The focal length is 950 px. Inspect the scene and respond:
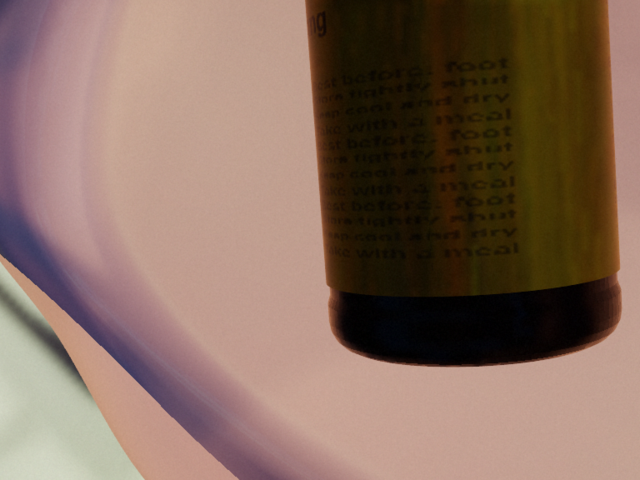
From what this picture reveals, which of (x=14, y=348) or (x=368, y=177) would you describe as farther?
(x=14, y=348)

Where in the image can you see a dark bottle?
(435, 157)

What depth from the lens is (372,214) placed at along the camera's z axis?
0.468ft

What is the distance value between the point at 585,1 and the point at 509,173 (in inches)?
1.13

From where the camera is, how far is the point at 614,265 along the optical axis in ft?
0.486

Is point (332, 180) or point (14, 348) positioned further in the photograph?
point (14, 348)

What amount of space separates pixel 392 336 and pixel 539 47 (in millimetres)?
47

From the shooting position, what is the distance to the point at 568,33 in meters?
0.138

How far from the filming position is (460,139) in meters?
0.135

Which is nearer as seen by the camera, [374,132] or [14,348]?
[374,132]

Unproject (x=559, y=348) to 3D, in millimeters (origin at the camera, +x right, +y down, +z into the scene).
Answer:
(36, 16, 141)

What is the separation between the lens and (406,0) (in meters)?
0.135

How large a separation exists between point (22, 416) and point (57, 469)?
0.015m

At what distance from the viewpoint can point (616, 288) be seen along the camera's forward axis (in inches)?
5.91

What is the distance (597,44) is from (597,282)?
0.036 meters

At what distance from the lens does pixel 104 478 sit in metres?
0.219

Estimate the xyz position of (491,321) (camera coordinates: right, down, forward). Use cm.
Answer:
(2.5, 1.2, 13.8)

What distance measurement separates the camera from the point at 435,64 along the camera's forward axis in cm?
13.5
